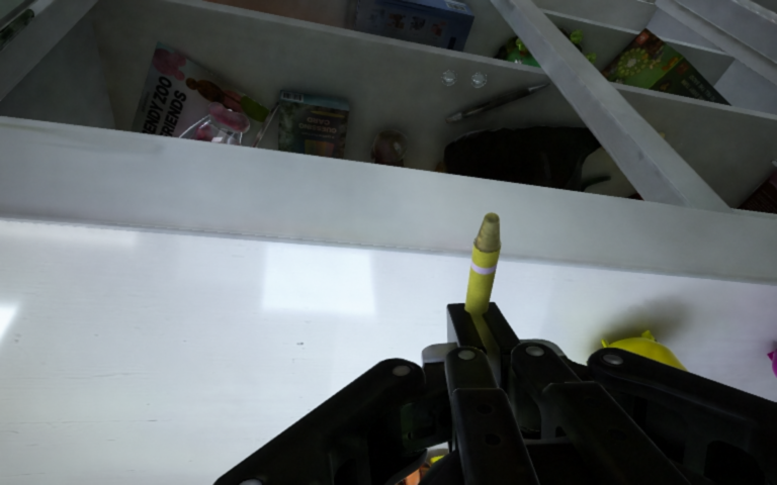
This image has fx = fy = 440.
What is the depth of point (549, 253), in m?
0.22
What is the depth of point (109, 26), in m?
0.47
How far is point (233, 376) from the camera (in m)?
0.26
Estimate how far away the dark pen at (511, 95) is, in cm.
55.5
